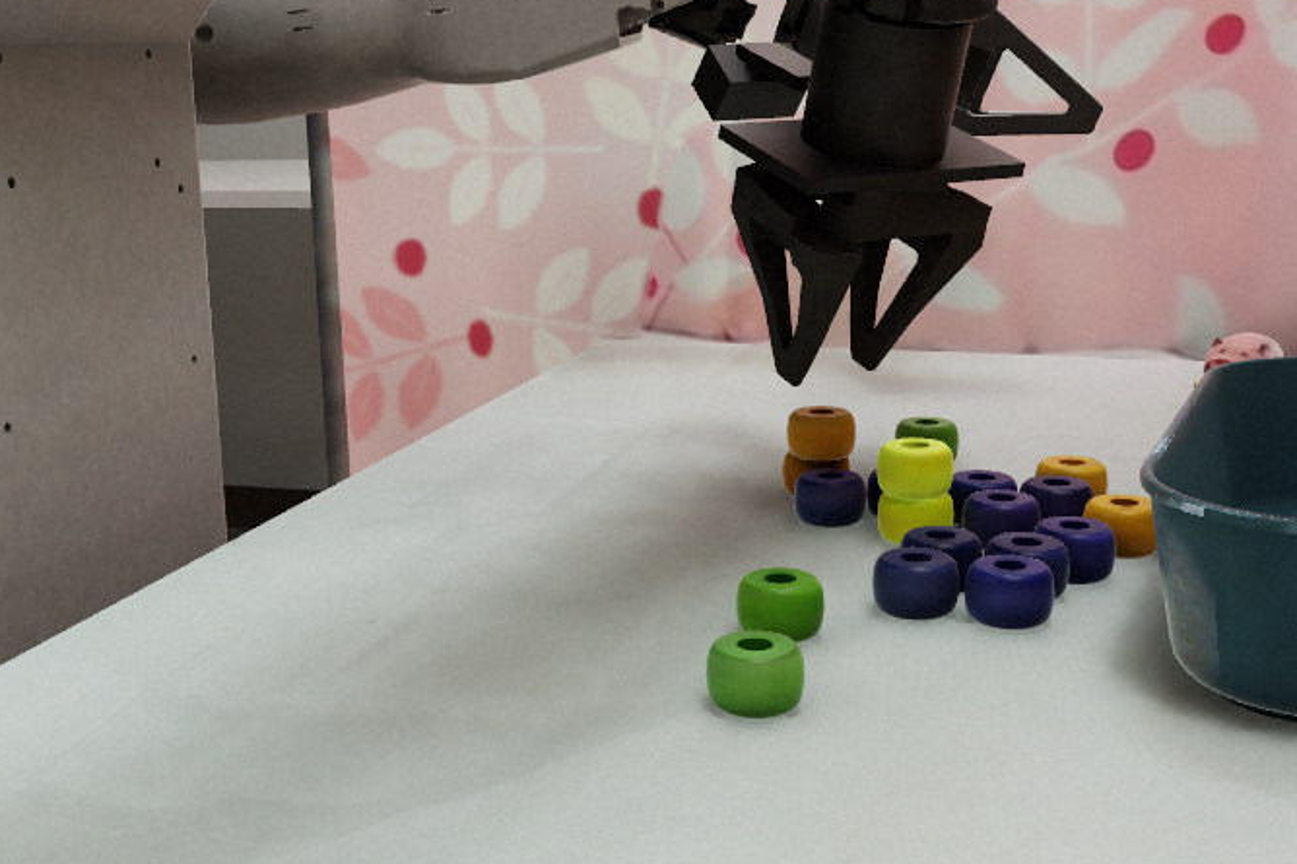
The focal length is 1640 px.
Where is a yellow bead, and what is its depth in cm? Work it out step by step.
Position in the image: (913, 461)
Endpoints: (877, 468), (953, 468)
Apparent size = 953 - 877 = 76 px
Actual size ≈ 2.8 cm
Distance = focal length × actual size / apparent size = 1640 × 2.8 / 76 = 60.4 cm
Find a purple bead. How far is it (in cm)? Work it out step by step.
Position in the image: (993, 595)
Endpoints: (965, 592), (1054, 592)
Apparent size = 1054 - 965 = 89 px
Actual size ≈ 2.8 cm
Distance = focal length × actual size / apparent size = 1640 × 2.8 / 89 = 51.6 cm
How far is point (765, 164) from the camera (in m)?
0.628
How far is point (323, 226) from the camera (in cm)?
115.3
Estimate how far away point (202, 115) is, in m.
0.933
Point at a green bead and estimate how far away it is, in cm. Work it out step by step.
Position in the image: (765, 589)
Endpoints: (736, 592), (824, 611)
Apparent size = √((824 - 736)² + (611 - 592)²) = 90 px
Actual size ≈ 2.9 cm
Distance = focal length × actual size / apparent size = 1640 × 2.9 / 90 = 52.8 cm
